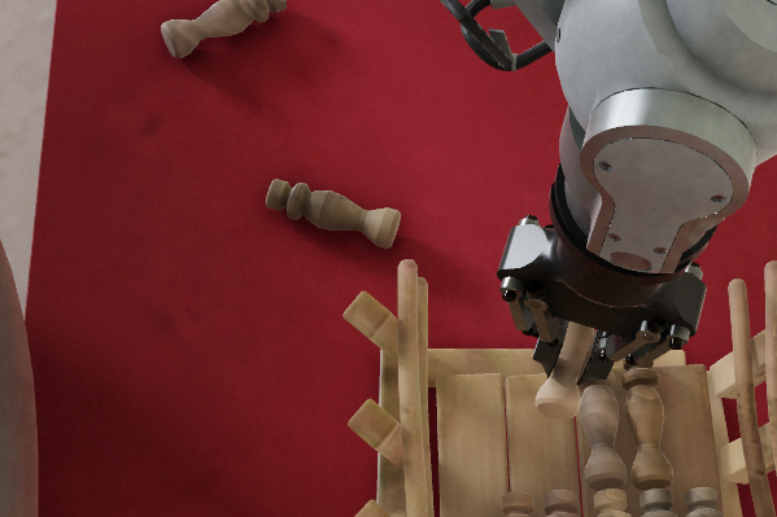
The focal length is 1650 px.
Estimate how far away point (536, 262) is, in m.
0.725
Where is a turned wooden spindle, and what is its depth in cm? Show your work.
Location: (309, 204)
Edge pixels: (267, 192), (396, 231)
Span in pixels = √((396 − 267)² + (231 − 192)²) = 135 px
Physical span ≈ 7.7 cm
Depth = focal length × physical span / span in pixels = 1650 × 7.7 / 135 = 94.1 cm
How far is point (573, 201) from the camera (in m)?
0.651
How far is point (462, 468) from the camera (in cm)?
87.0
